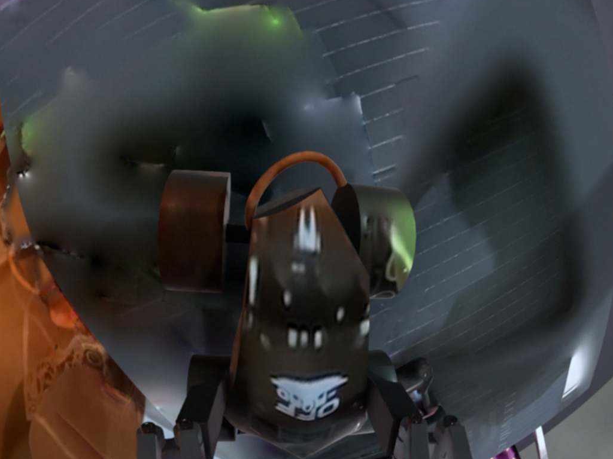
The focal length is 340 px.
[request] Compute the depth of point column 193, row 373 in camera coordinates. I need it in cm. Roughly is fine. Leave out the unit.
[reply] 18
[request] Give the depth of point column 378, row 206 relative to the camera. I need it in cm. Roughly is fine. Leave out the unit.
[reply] 16
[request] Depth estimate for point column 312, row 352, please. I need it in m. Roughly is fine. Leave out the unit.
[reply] 0.12
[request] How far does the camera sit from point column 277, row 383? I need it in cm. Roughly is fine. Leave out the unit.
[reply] 13
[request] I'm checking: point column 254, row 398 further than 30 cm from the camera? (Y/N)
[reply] N
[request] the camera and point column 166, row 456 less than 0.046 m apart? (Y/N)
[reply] N
